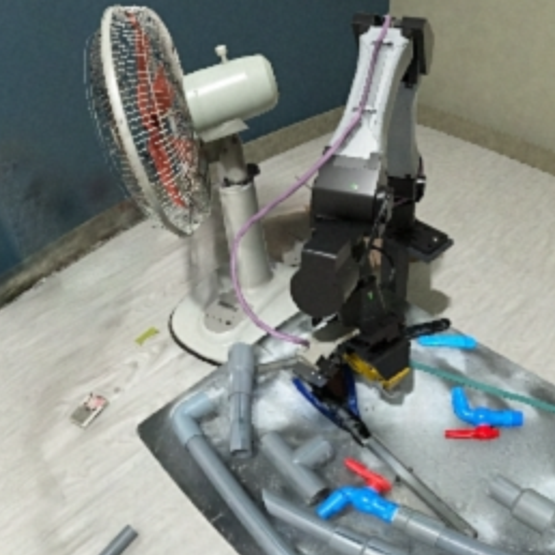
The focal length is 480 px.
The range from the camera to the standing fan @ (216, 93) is eighty centimetres.
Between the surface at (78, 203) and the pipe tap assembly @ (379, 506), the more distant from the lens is the surface at (78, 203).
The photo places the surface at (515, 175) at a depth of one hundred sixty centimetres.
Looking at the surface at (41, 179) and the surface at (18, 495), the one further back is the surface at (41, 179).
